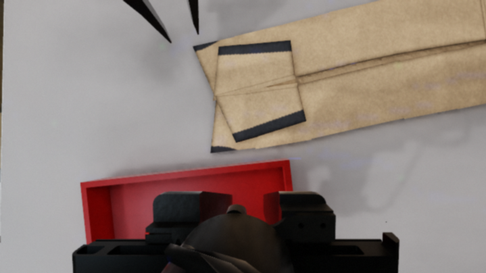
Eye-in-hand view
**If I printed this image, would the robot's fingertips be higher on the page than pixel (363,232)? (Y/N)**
Y

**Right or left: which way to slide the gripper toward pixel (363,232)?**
Right

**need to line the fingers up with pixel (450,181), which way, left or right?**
Right

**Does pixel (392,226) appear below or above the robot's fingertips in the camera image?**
Below

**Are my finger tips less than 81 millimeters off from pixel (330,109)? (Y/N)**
N

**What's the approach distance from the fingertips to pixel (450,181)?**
Around 6.8 centimeters

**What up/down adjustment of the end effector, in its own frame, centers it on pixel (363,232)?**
7.7 centimeters down

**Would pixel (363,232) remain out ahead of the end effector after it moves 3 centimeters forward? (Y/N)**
Y

